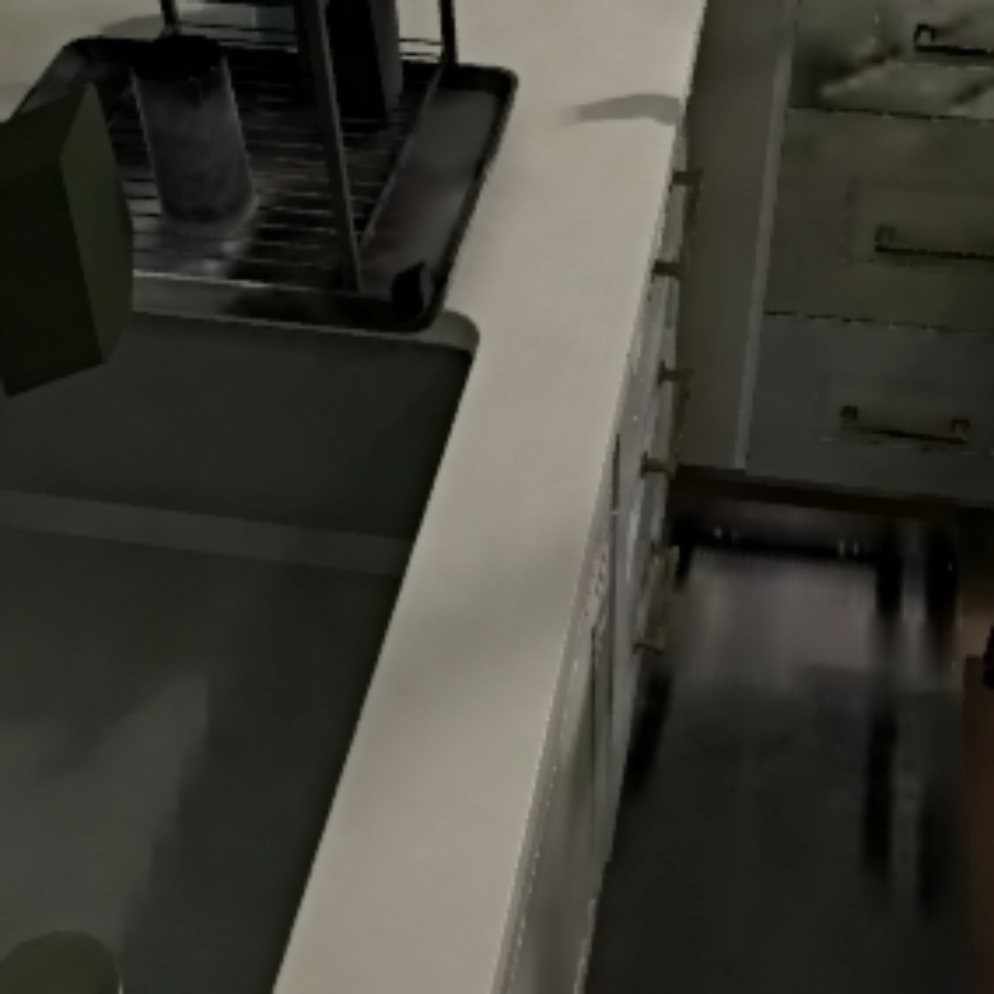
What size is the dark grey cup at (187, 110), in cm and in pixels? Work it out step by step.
Actual span ≈ 12.2 cm
Edges: (171, 35), (215, 233)
Apparent span = √((215 − 171)² + (233 − 35)²) = 203 px
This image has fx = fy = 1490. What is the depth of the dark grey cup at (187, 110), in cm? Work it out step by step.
Distance from the camera = focal length × actual span / apparent span = 1490 × 12.2 / 203 = 89.5 cm
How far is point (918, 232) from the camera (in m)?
1.621
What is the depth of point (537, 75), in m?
1.147
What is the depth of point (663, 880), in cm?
167.4
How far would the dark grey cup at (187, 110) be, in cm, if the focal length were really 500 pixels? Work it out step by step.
Distance from the camera = focal length × actual span / apparent span = 500 × 12.2 / 203 = 30.0 cm
